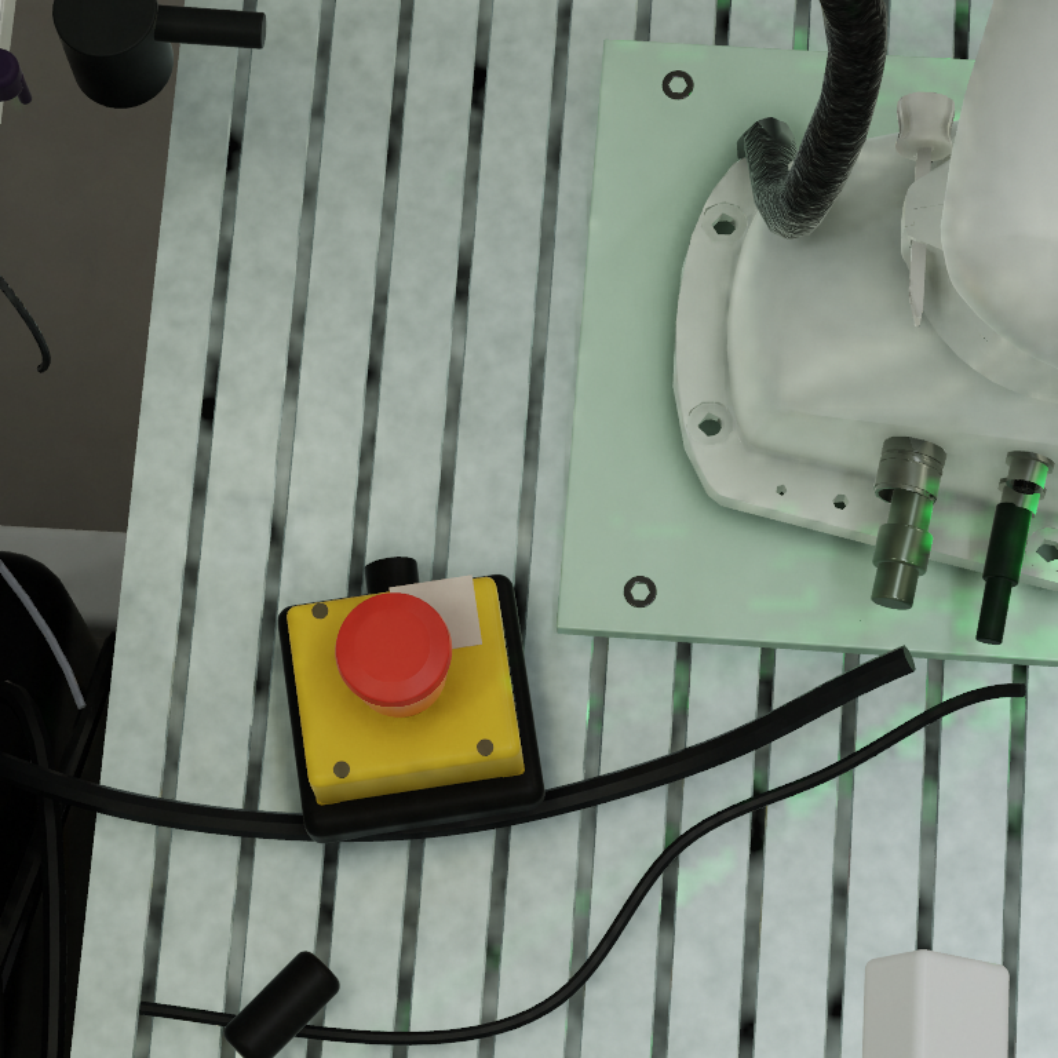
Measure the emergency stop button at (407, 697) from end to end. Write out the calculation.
True size: about 10.1 cm
Endpoints: (386, 558), (427, 826)
Apparent size = sqrt((427 - 386)^2 + (826 - 558)^2) = 271 px
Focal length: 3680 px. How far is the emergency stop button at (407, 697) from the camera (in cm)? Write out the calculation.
Distance from the camera = focal length * true size / apparent size = 3680 * 10.1 / 271 = 137.2 cm
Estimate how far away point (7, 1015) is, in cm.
147.4
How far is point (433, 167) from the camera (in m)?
1.42
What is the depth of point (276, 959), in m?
1.33
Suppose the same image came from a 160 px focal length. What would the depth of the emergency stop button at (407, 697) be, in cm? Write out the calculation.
Distance from the camera = focal length * true size / apparent size = 160 * 10.1 / 271 = 6.0 cm
